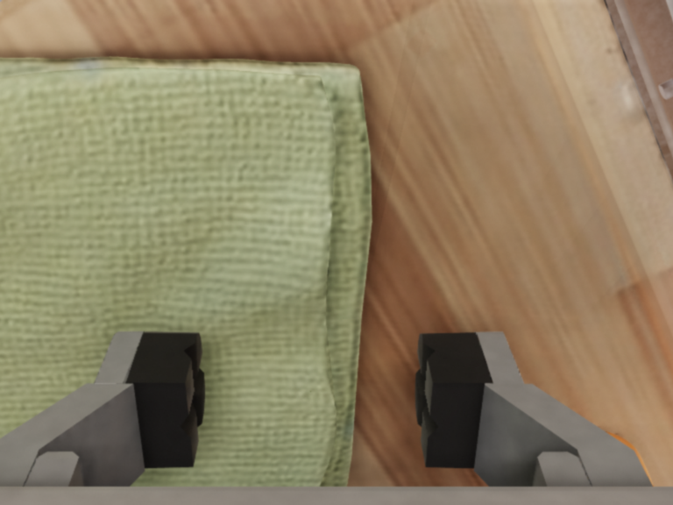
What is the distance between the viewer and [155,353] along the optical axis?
130 millimetres

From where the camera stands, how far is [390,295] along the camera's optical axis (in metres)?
0.157

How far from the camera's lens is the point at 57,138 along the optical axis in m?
0.131

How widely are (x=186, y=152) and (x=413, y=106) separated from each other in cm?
4.1

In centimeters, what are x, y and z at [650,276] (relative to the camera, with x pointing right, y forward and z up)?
(6.2, 15.8, -0.5)

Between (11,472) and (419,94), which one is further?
(419,94)

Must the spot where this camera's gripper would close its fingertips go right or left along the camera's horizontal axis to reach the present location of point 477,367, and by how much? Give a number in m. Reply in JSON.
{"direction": "right", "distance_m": 0.028}

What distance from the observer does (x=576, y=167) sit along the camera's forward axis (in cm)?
14.6

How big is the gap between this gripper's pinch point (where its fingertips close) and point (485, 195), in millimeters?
45

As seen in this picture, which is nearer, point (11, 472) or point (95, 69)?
point (11, 472)

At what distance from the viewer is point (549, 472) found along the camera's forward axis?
105 millimetres

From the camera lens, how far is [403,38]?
0.439 ft

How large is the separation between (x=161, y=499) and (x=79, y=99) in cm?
7.0

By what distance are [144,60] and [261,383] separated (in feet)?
0.214

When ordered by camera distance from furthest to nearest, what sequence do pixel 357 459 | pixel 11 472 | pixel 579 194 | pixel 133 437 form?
pixel 357 459 → pixel 579 194 → pixel 133 437 → pixel 11 472

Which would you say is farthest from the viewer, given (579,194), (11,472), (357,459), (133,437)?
(357,459)

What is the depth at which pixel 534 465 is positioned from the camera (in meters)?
0.118

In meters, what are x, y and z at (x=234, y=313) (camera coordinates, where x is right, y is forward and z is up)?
(-0.019, 0.147, -0.011)

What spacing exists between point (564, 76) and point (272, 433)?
0.292 ft

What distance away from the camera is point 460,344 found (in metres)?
0.133

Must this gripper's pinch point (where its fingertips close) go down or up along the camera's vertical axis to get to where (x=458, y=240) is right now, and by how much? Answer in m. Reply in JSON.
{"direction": "up", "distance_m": 0.022}

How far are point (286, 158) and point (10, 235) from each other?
0.052 m

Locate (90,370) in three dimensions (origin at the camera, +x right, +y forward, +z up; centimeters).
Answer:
(-4.8, 15.3, -2.3)

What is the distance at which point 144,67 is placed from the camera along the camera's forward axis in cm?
12.9

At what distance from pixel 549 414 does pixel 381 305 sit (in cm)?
5.0

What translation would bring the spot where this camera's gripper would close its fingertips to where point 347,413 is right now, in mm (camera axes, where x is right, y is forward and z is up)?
(7, 19, -14)

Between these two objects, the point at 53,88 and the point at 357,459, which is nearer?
the point at 53,88
